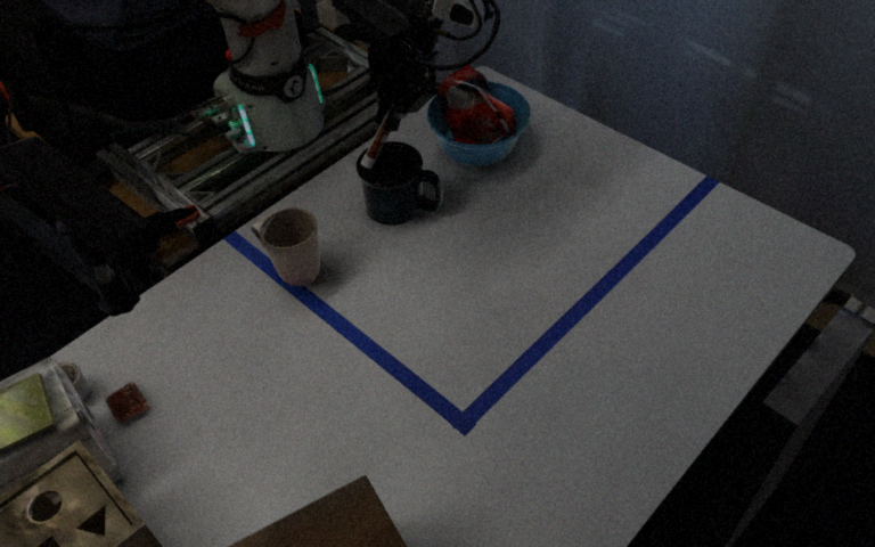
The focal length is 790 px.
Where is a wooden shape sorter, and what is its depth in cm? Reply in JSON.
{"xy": [82, 484], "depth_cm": 84.4}
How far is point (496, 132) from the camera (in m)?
1.33
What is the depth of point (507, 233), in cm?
125.1
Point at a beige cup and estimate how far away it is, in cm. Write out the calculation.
Pixel: (301, 263)
Edge pixels: (275, 212), (315, 276)
Apparent size = sqrt((315 - 275)^2 + (276 - 212)^2) = 75 px
Actual size ≈ 11.3 cm
Depth = focal length * actual size / apparent size = 790 * 11.3 / 75 = 119.0 cm
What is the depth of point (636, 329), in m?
1.12
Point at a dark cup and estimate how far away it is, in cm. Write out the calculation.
Pixel: (403, 182)
Edge pixels: (362, 193), (430, 170)
Apparent size = sqrt((430 - 362)^2 + (193 - 170)^2) = 72 px
Actual size ≈ 11.4 cm
Depth = focal length * actual size / apparent size = 790 * 11.4 / 72 = 125.1 cm
